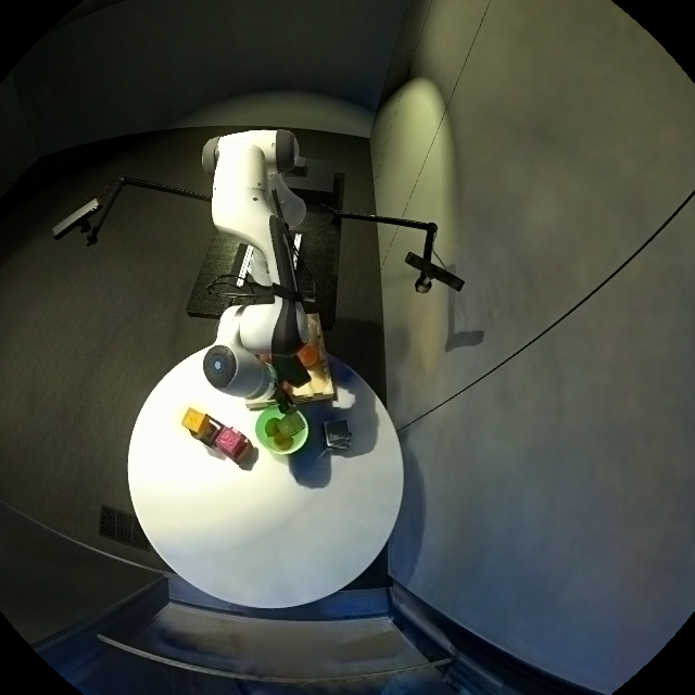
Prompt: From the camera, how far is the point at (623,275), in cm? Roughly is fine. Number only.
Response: 45

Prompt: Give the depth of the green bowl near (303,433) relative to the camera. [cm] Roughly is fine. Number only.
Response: 87

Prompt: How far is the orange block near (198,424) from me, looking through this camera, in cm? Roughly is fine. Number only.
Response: 69

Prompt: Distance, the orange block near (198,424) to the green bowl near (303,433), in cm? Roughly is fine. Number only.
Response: 31

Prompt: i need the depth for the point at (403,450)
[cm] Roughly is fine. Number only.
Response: 170

